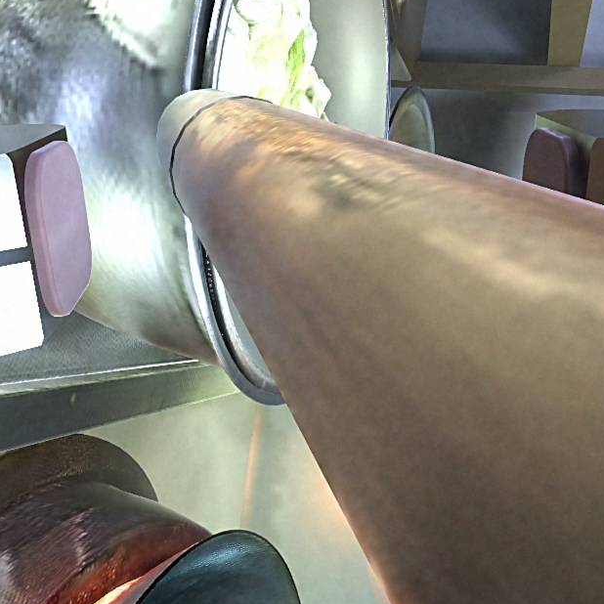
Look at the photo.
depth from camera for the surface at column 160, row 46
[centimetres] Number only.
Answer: 28.1
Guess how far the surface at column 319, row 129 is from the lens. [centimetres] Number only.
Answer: 9.4
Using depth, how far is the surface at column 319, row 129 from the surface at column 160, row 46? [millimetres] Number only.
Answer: 213
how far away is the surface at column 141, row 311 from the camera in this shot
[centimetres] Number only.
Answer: 34.1
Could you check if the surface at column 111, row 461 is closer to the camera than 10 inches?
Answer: No
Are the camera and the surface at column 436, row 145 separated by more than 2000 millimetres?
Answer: No
